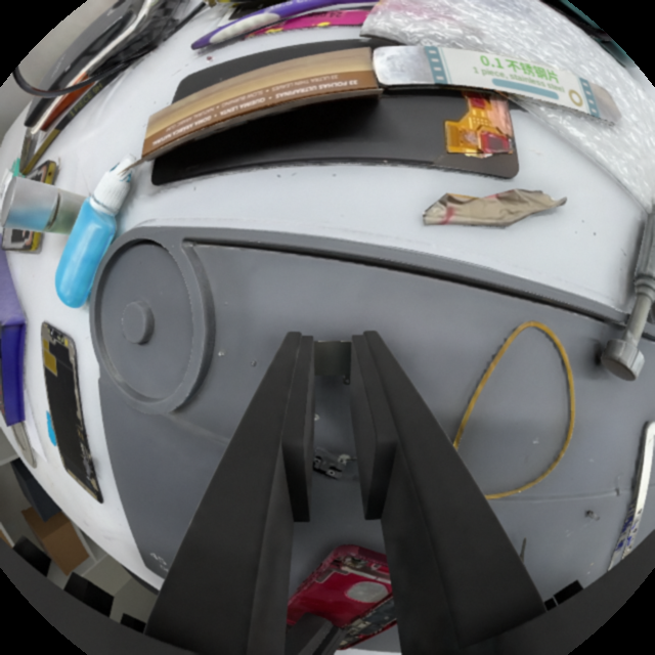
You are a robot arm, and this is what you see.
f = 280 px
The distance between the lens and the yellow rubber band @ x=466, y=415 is eight centimetres.
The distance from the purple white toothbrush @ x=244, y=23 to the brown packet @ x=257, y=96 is seven centimetres.
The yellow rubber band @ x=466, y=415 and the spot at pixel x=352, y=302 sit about five centimetres from each other.
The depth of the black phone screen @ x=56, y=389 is fourteen centimetres.
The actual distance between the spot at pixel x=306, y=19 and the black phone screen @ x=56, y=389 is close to twenty-nine centimetres.
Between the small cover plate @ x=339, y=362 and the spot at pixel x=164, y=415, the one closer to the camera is the small cover plate @ x=339, y=362.
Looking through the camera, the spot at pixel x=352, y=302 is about nine centimetres away.
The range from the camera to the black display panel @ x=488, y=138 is seven centimetres.
